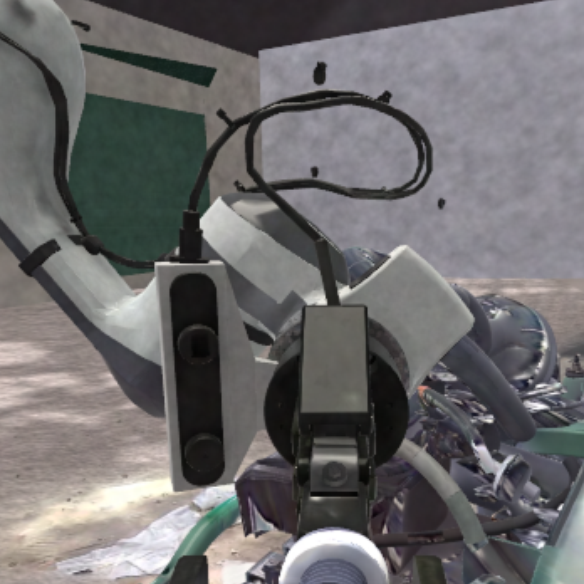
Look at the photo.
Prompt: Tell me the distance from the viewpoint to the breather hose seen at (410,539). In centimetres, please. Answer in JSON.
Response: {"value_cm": 60.1}

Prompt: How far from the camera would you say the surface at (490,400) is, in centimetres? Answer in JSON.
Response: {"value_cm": 58.9}

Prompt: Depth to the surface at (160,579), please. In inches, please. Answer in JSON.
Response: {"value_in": 28.1}

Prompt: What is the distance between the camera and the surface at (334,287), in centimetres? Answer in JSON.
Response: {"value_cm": 32.8}

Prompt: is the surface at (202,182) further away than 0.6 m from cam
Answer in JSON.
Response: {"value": false}

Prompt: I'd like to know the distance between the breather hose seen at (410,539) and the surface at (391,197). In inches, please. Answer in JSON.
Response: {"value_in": 14.3}

